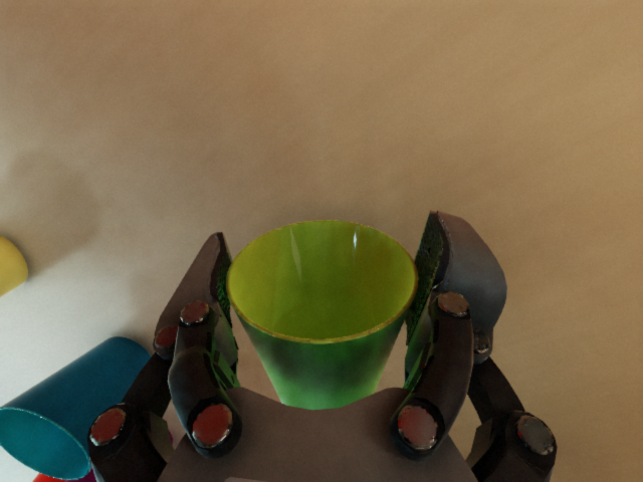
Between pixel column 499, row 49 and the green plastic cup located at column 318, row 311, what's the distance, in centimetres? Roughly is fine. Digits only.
17
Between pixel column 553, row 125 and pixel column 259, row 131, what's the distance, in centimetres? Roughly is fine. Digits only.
16
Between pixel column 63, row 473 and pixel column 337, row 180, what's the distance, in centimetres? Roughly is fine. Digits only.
29
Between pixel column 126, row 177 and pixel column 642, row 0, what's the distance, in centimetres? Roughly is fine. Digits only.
29
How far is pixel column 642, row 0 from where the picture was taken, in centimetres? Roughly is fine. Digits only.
13
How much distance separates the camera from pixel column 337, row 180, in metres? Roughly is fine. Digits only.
0.18
